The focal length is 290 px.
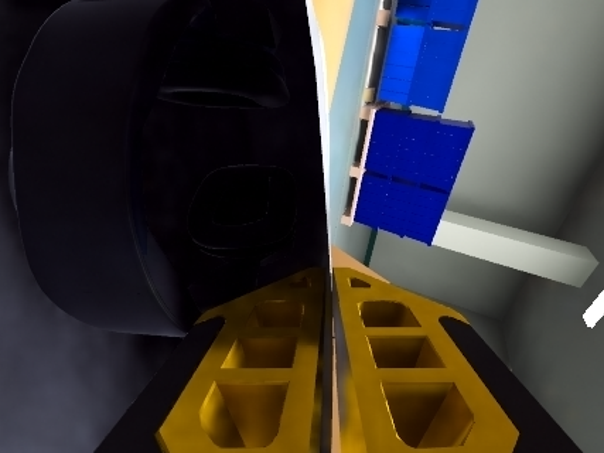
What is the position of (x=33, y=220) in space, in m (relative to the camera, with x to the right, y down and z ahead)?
(-0.087, -0.002, 0.102)

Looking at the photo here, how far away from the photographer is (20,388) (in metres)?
0.11

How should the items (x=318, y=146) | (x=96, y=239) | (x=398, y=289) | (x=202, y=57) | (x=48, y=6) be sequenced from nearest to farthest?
(x=398, y=289), (x=96, y=239), (x=48, y=6), (x=202, y=57), (x=318, y=146)

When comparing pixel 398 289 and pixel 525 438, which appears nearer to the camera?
pixel 525 438

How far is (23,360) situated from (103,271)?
4.8 cm

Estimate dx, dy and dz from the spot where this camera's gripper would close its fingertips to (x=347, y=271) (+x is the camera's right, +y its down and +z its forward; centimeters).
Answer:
(0.4, -0.4, -0.9)

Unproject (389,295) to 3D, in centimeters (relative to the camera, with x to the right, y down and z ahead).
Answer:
(2.1, 1.6, 6.8)

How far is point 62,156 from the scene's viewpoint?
0.10 meters

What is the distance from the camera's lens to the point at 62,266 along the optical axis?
108mm

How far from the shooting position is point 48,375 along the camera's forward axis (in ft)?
0.41

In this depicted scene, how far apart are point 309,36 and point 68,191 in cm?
17.3

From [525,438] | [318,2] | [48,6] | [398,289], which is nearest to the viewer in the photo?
[525,438]

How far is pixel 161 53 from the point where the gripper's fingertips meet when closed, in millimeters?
94

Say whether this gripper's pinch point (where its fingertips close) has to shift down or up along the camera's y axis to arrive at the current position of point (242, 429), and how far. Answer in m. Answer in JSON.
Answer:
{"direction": "down", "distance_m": 0.021}

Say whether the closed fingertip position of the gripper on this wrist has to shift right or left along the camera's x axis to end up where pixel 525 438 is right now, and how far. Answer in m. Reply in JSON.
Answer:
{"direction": "right", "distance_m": 0.019}

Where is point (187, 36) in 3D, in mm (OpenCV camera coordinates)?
(-59, -99, 157)

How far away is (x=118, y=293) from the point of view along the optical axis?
0.11 metres

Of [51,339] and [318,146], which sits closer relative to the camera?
[51,339]

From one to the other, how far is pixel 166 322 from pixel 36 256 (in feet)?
0.16

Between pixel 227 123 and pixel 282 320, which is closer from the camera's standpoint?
pixel 282 320

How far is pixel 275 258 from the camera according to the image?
254 millimetres

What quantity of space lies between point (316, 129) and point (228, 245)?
0.11m

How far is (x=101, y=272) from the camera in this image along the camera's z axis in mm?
108

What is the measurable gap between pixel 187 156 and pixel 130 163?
15.4 cm

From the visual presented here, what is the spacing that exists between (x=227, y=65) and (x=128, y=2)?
5.3 centimetres

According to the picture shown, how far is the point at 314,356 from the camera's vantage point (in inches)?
1.94

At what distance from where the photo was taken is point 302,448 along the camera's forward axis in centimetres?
3.5
